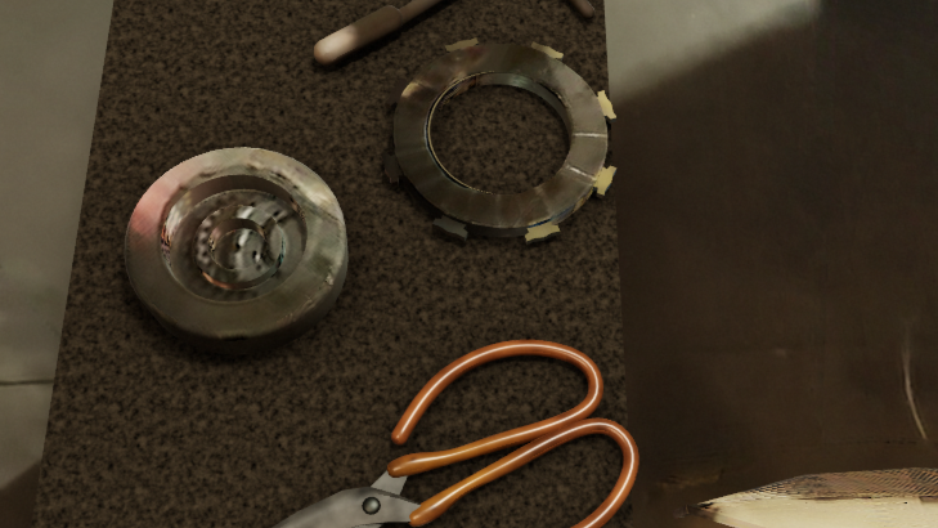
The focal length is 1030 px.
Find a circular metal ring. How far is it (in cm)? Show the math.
Pixel: (542, 216)
Opposite edges: (392, 134), (607, 147)
Apparent span = sqrt((607 - 392)^2 + (147 - 134)^2) = 215 px
Physical span ≈ 11.1 cm
Depth = focal length * physical span / apparent span = 1030 * 11.1 / 215 = 53.2 cm
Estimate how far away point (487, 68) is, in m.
0.55
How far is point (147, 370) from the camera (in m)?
0.49
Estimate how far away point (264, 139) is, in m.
0.54
